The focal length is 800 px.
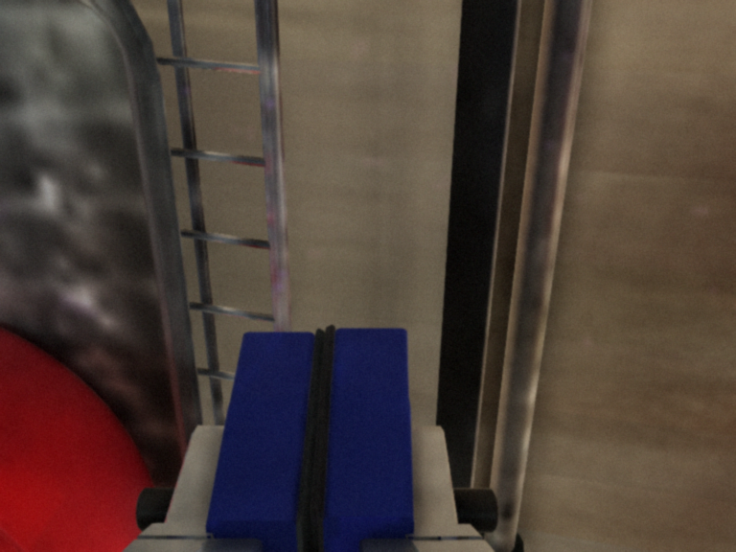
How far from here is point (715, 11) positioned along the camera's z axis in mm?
228

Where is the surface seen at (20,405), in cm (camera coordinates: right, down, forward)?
(-7.1, 2.6, 16.3)

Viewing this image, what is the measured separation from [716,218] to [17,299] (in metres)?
0.208

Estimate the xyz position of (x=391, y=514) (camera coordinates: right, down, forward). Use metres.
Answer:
(0.002, 0.025, 0.083)

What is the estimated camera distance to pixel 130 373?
181 mm

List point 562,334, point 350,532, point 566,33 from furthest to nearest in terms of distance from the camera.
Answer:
1. point 562,334
2. point 566,33
3. point 350,532

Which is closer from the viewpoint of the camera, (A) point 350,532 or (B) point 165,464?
(A) point 350,532

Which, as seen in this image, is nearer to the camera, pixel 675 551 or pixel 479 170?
pixel 479 170

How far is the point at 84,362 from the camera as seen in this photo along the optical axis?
0.183 metres

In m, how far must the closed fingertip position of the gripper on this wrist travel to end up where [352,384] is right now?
0.019

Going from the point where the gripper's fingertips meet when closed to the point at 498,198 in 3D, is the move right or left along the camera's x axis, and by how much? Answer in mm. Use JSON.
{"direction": "right", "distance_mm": 43}

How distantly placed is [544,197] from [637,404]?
0.102 metres

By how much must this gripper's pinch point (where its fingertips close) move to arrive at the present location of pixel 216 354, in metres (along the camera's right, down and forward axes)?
(-0.027, 0.002, 0.056)

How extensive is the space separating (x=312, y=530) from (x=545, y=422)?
24.5 cm

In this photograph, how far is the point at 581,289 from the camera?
11.15 inches

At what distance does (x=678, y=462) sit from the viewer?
309mm

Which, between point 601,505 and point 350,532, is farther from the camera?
point 601,505

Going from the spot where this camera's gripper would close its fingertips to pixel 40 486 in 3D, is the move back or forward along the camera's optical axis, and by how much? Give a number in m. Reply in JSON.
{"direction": "forward", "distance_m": 0.035}

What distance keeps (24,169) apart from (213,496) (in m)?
0.101

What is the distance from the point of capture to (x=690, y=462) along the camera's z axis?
12.11 inches

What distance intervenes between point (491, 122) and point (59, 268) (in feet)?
0.379

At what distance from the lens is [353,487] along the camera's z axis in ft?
0.282

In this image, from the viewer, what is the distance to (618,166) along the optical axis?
0.846ft

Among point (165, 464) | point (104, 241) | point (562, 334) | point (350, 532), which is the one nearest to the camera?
point (350, 532)

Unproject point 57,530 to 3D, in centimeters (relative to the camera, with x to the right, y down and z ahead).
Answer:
(-5.9, 4.9, 15.3)

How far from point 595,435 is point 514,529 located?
0.051m

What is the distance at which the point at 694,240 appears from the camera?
0.864ft
